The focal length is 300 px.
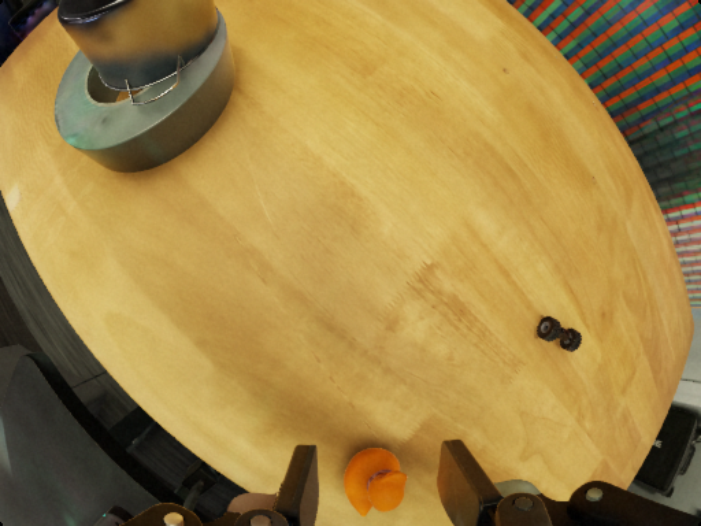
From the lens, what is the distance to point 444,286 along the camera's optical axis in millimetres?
209

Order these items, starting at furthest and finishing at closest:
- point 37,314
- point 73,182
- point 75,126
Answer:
point 37,314, point 73,182, point 75,126

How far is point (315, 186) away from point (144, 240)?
0.412 feet

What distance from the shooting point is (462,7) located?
24.0 cm

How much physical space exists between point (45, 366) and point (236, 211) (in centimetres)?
22.4

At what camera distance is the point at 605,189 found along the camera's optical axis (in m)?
0.260

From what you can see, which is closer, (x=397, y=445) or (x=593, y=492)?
(x=593, y=492)

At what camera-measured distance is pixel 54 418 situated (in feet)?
0.451

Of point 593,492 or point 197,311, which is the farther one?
point 197,311

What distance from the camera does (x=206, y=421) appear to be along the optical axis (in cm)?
17.2

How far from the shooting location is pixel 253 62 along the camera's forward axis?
0.193m

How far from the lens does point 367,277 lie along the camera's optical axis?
199mm

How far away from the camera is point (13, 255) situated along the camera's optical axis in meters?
0.683

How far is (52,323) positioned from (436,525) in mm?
1321

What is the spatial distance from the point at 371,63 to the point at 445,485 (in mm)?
275

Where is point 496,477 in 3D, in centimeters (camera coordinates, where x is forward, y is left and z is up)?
(21.0, -13.8, -20.3)

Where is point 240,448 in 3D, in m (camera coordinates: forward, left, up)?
(0.175, 0.078, -0.131)
